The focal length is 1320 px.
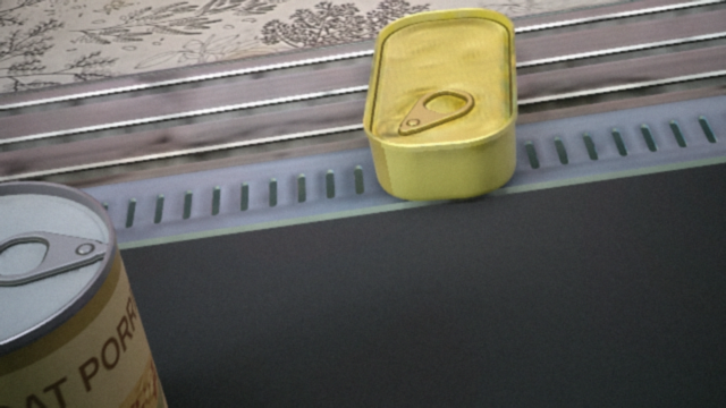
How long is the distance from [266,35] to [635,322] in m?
0.265

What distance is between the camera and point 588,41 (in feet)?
1.839

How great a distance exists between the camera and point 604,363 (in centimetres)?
39.9

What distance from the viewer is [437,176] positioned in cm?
46.8

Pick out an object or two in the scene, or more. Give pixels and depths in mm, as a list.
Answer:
- yellow sardine tin [469, 135]: 467 mm

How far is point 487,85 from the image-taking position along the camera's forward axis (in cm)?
49.5

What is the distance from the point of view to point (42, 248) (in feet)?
1.125

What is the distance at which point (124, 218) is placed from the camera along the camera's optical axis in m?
0.498

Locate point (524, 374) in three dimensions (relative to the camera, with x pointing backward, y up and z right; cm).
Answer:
(-39.9, -5.2, 4.9)

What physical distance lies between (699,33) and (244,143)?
196mm

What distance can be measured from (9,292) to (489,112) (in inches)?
8.18

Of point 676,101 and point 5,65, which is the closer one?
point 676,101

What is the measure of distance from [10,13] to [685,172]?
0.364 metres

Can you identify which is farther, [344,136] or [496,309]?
[344,136]

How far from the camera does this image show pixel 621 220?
17.89 inches

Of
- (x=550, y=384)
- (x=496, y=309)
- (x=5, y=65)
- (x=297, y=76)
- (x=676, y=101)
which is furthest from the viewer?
(x=5, y=65)

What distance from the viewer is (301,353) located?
422mm

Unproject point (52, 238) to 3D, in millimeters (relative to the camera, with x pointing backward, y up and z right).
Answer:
(-343, -9, -81)
